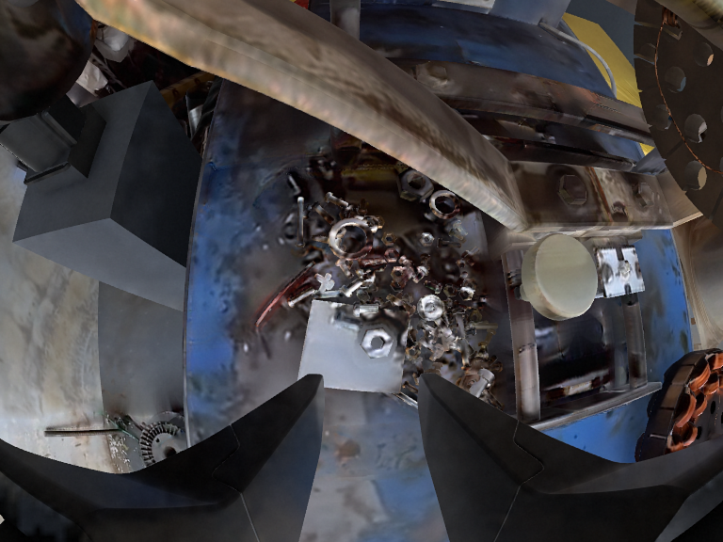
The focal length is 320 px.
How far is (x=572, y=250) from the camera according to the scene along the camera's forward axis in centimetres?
10.8

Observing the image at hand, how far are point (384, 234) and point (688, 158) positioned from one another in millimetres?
148

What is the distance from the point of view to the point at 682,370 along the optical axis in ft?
0.416

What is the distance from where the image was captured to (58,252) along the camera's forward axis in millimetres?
210

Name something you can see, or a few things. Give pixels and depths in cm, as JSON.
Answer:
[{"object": "big steel nut", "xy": [409, 177], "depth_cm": 17.3}, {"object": "white cord", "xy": [550, 28], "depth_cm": 24.3}]

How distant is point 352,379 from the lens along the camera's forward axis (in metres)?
0.141

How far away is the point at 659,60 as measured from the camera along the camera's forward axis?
0.068m

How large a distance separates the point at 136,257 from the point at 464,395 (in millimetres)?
300

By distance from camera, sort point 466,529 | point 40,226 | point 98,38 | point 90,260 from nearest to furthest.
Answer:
1. point 466,529
2. point 40,226
3. point 90,260
4. point 98,38

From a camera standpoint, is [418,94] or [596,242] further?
[596,242]

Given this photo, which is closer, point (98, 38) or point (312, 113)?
point (312, 113)

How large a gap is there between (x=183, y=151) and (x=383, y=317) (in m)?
0.284

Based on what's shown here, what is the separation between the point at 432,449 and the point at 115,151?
278 millimetres

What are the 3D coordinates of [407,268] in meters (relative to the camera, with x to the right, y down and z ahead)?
(0.023, -0.001, 0.165)

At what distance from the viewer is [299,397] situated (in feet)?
0.212

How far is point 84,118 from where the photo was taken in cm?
16.6

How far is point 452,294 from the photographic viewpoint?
0.532 ft

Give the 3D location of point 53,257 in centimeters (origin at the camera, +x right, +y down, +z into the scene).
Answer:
(-30.3, -1.3, 21.7)
